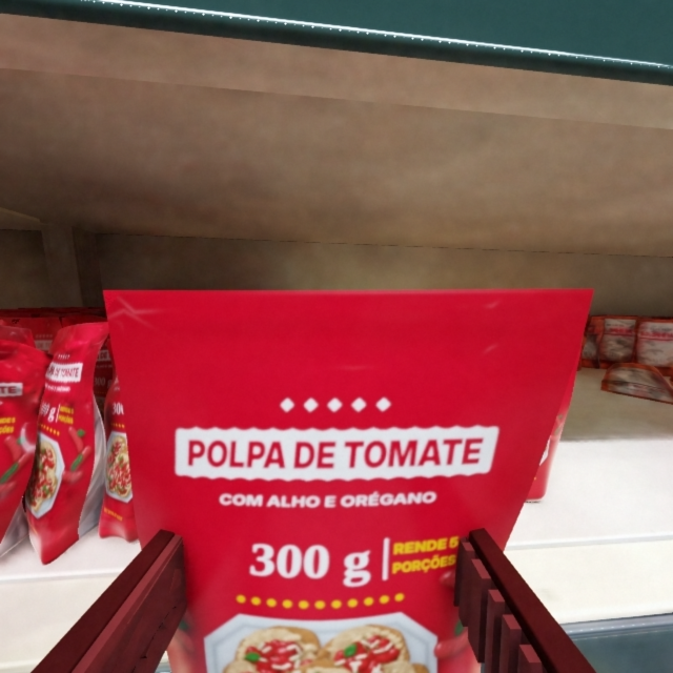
Which has the larger distance to the camera, the sauce pouch located at (613,339) or the fallen pouch located at (640,382)? -> The sauce pouch
Which has the larger distance to the camera, the point at (518,15) or the point at (61,333)? -> The point at (61,333)
Which has the larger distance to the camera, the point at (251,77) or the point at (629,154)? -> The point at (629,154)
Which has the larger distance to the camera, the point at (516,277) or the point at (138,13)? -> The point at (516,277)
how far away is the point at (629,154) from the fallen pouch located at (640,382) -> 0.568 m
does the camera sit more than 2 m from the point at (416,268) -> No
Any idea how far the point at (138,13) is from the sauce pouch located at (613,339)? -> 1.212 m
How far is the point at (251,77) to the point at (416,268)? -> 0.745 m
